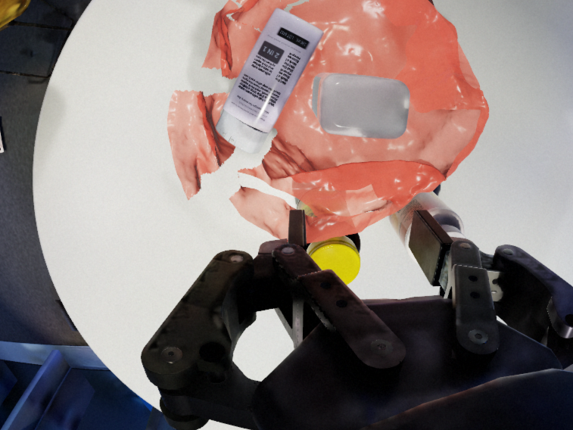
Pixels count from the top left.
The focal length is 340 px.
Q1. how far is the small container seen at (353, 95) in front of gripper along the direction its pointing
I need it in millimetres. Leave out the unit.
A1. 57

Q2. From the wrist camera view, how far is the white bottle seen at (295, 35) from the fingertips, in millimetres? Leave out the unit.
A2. 158

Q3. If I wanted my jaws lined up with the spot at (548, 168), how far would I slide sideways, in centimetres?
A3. right by 26.9

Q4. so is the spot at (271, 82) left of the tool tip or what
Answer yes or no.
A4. yes

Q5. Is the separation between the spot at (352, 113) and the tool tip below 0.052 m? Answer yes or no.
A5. no

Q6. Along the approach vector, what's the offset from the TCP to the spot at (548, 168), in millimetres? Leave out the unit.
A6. 159

